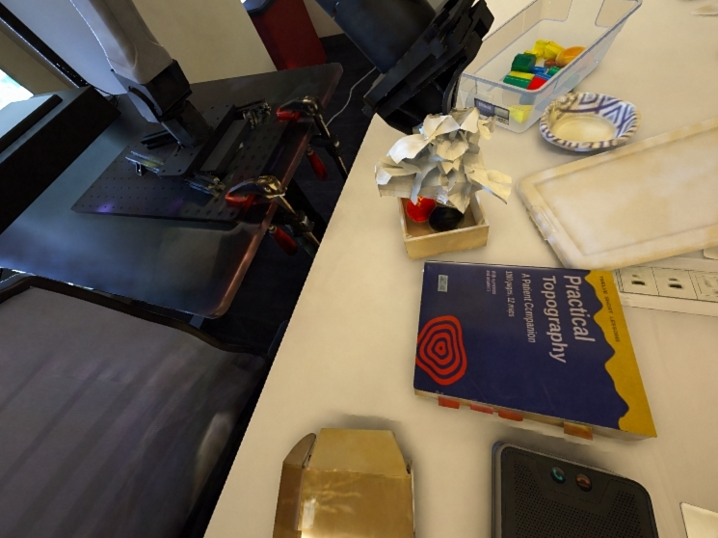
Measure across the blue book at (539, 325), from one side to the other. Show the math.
Physical span ≈ 19.0 cm
Edge pixels: (534, 422), (543, 267)
Apparent span = √((543 − 534)² + (422 − 267)²) = 155 px
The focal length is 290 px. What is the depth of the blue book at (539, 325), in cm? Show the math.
Depth = focal length × physical span / apparent span = 290 × 19.0 / 155 = 35.5 cm
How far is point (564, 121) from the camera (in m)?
0.580
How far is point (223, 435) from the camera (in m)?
0.661
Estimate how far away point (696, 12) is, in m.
0.653
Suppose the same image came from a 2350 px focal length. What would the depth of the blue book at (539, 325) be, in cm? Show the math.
Depth = focal length × physical span / apparent span = 2350 × 19.0 / 155 = 288.1 cm
